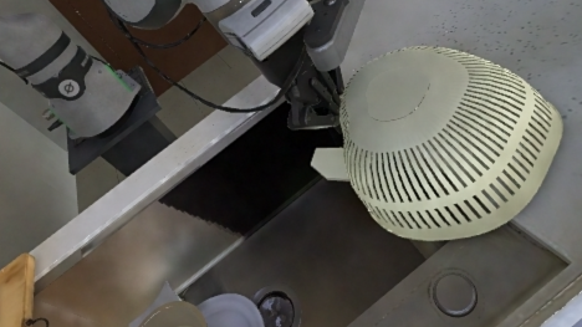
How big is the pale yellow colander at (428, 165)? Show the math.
Actual span ~ 19.9 cm
Opposite edges: (394, 233), (482, 58)
Span in the image = sqrt((482 - 394)**2 + (233 - 58)**2) = 196 px
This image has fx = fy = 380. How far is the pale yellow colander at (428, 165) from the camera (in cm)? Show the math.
Depth = focal length * actual span / span in the image = 380 * 19.9 / 196 = 38.6 cm
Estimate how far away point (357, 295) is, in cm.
59.7
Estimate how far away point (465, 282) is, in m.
0.348
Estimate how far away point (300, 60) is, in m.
0.367
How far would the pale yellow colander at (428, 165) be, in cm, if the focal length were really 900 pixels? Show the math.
Depth = focal length * actual span / span in the image = 900 * 19.9 / 196 = 91.4 cm
